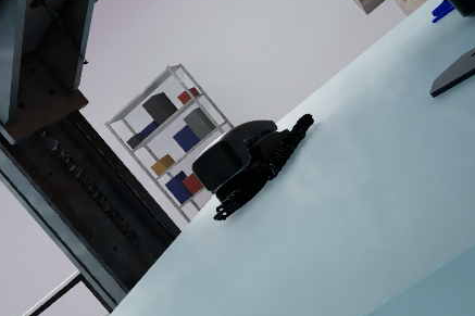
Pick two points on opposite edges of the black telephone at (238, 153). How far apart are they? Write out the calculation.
True size ≈ 4.2 cm
Edges: (223, 133), (247, 166)
Size in the image = √((247 − 223)² + (166 − 133)²) = 41 px
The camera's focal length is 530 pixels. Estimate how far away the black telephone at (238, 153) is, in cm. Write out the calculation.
Depth = focal length × true size ÷ size in the image = 530 × 4.2 ÷ 41 = 54.3 cm
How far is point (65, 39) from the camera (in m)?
0.756
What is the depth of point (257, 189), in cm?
52.2
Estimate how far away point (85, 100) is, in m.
0.813
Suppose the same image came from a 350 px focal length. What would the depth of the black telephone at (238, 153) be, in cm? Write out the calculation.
Depth = focal length × true size ÷ size in the image = 350 × 4.2 ÷ 41 = 35.9 cm
